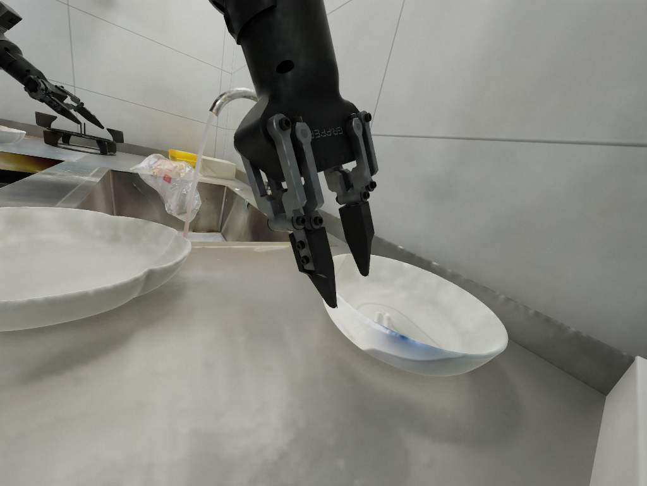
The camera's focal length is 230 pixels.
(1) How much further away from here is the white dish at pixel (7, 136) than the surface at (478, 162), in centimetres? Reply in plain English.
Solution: Roughly 37.0cm.
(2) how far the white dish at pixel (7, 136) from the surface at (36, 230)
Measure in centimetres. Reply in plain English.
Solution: It comes to 85.4cm.
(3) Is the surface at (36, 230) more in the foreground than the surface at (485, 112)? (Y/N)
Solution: Y
